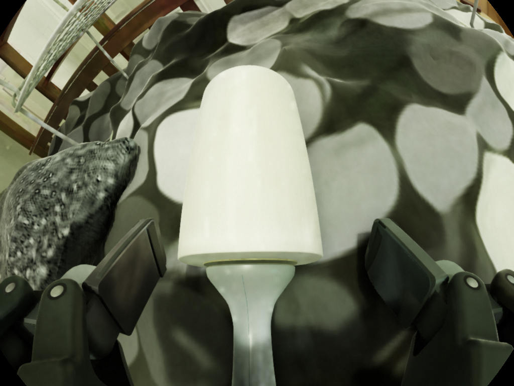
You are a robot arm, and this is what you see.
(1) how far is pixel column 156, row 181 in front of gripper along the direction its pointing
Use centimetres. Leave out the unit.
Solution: 7.6
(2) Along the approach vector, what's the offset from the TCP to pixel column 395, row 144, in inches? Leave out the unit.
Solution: 1.1
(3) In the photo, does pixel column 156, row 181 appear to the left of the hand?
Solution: yep
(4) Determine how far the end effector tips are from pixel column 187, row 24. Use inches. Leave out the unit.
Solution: 14.5
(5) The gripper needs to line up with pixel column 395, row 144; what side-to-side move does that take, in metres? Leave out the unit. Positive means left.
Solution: -0.073
